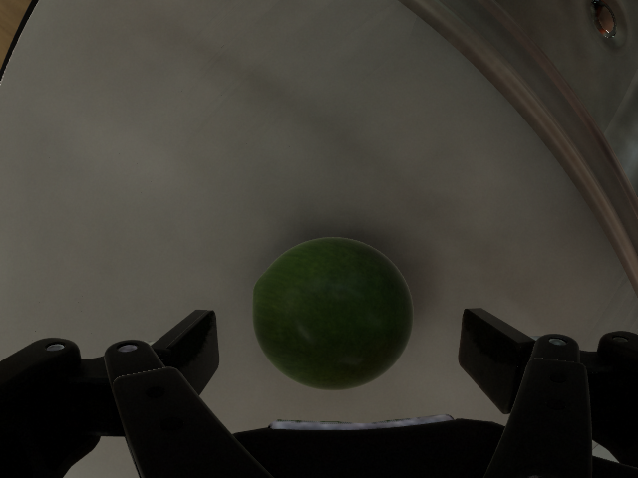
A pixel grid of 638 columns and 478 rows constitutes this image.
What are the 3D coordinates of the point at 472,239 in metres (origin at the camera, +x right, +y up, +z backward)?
(0.074, 0.000, -0.148)

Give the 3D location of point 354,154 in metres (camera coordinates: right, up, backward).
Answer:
(0.015, 0.036, -0.137)

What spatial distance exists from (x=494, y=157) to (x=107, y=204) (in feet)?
0.620

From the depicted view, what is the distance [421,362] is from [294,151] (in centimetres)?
13.0

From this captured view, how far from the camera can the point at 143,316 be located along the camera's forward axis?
16.1 centimetres

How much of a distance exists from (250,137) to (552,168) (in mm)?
148

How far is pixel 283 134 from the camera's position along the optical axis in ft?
0.440

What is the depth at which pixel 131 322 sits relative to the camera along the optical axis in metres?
0.163

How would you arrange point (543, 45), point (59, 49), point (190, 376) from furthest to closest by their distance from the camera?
1. point (543, 45)
2. point (59, 49)
3. point (190, 376)

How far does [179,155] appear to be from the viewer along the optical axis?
0.136m

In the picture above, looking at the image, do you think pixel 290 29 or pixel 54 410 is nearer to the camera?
pixel 54 410

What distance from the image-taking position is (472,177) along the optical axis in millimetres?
139

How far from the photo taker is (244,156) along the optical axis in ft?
0.449

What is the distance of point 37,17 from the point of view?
108 millimetres

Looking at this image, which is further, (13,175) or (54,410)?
(13,175)

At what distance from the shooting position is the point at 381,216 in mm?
145

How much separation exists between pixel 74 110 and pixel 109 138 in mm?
29
